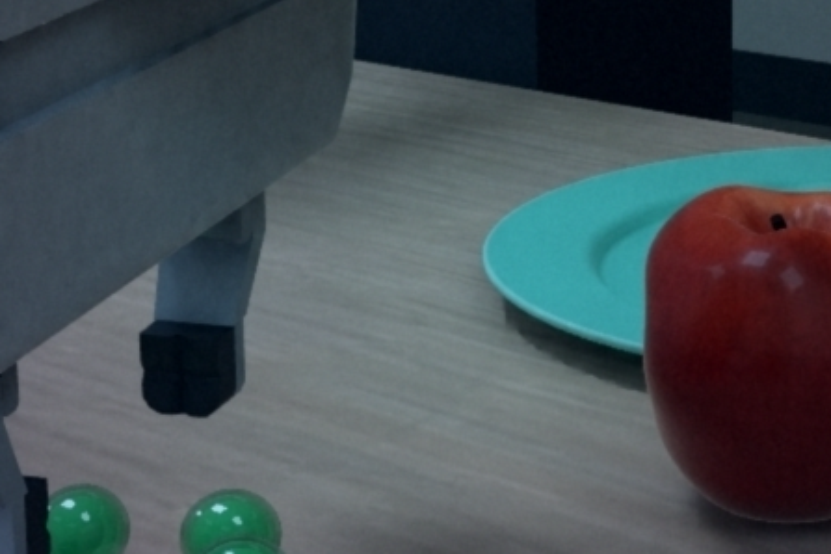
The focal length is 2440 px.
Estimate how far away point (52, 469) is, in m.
0.606
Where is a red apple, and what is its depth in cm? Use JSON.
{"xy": [813, 372], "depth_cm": 52.6}
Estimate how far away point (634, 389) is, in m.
0.651
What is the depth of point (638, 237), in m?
0.774
